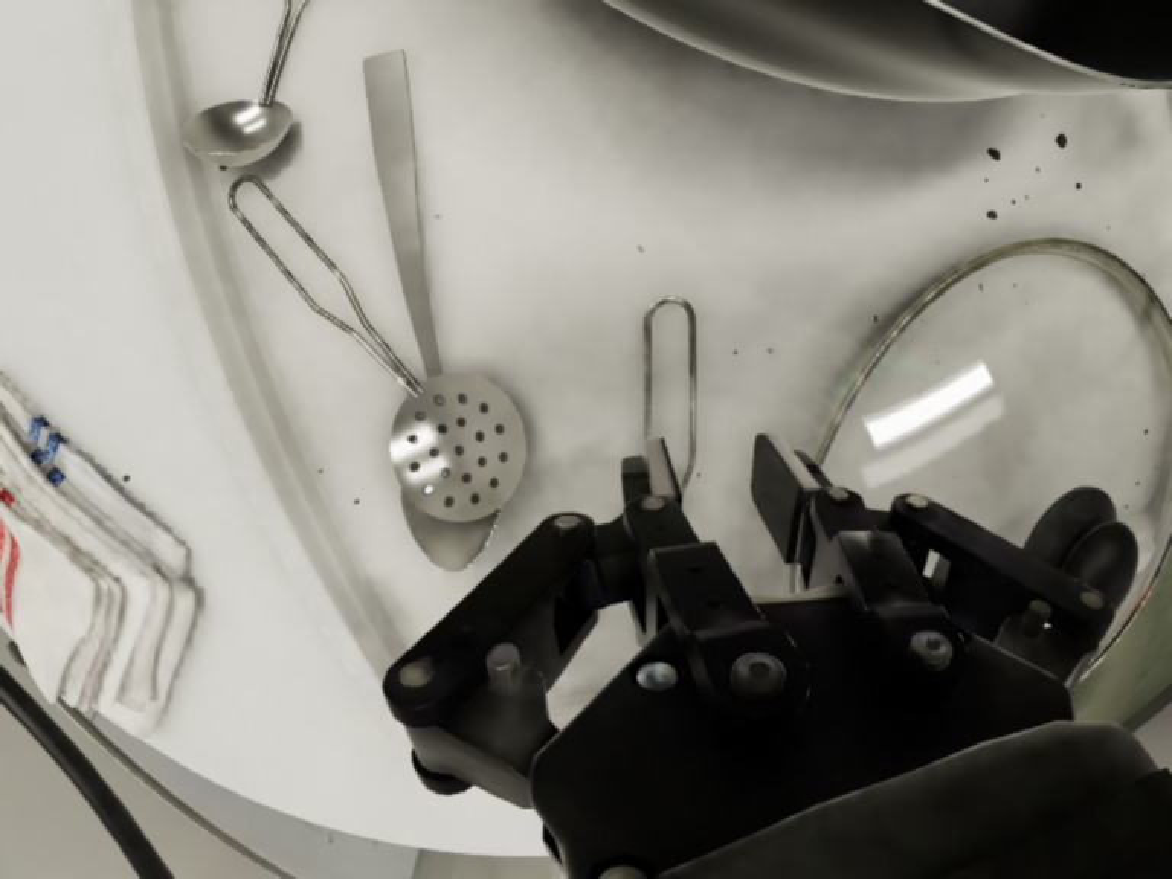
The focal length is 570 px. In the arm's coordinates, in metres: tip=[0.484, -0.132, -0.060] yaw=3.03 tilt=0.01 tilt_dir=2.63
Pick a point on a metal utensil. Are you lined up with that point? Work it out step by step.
Metal utensil: pixel (399, 171)
Spot straight below the gripper: (692, 430)
Error right in the image: about -0.091 m
Error up in the image: about 0.090 m
Image right, in the arm's axes = (cos(yaw), sin(yaw)) = (cos(3.03), sin(3.03)) = (-0.994, 0.111)
Image up, in the arm's axes = (-sin(yaw), cos(yaw)) = (-0.111, -0.994)
Move = error right * image right + error up * image up = -0.091 * (-0.994, 0.111) + 0.090 * (-0.111, -0.994) = (0.080, -0.100) m
New position = tip + move = (0.484, -0.132) + (0.080, -0.100) = (0.564, -0.232) m
Length of the move = sqrt(0.080^2 + (-0.100)^2) = 0.128 m
Lined up (within 0.02 m)? 0.128 >= 0.02, so no
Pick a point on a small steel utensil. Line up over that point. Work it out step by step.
Small steel utensil: pixel (208, 135)
Spot straight below the gripper: (692, 430)
Error right in the image: about -0.157 m
Error up in the image: about 0.115 m
Image right, in the arm's axes = (cos(yaw), sin(yaw)) = (cos(3.03), sin(3.03)) = (-0.994, 0.111)
Image up, in the arm's axes = (-sin(yaw), cos(yaw)) = (-0.111, -0.994)
Move = error right * image right + error up * image up = -0.157 * (-0.994, 0.111) + 0.115 * (-0.111, -0.994) = (0.143, -0.132) m
New position = tip + move = (0.484, -0.132) + (0.143, -0.132) = (0.627, -0.264) m
Length of the move = sqrt(0.143^2 + (-0.132)^2) = 0.195 m
Lined up before moving (within 0.02 m)? 0.195 >= 0.02, so no
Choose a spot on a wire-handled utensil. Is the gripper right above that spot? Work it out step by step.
Wire-handled utensil: pixel (453, 484)
Spot straight below the gripper: (692, 430)
Error right in the image: about -0.081 m
Error up in the image: about -0.013 m
Image right, in the arm's axes = (cos(yaw), sin(yaw)) = (cos(3.03), sin(3.03)) = (-0.994, 0.111)
Image up, in the arm's axes = (-sin(yaw), cos(yaw)) = (-0.111, -0.994)
Move = error right * image right + error up * image up = -0.081 * (-0.994, 0.111) + (-0.013) * (-0.111, -0.994) = (0.082, 0.004) m
New position = tip + move = (0.484, -0.132) + (0.082, 0.004) = (0.566, -0.128) m
Length of the move = sqrt(0.082^2 + 0.004^2) = 0.082 m
Lined up (within 0.02 m)? 0.082 >= 0.02, so no
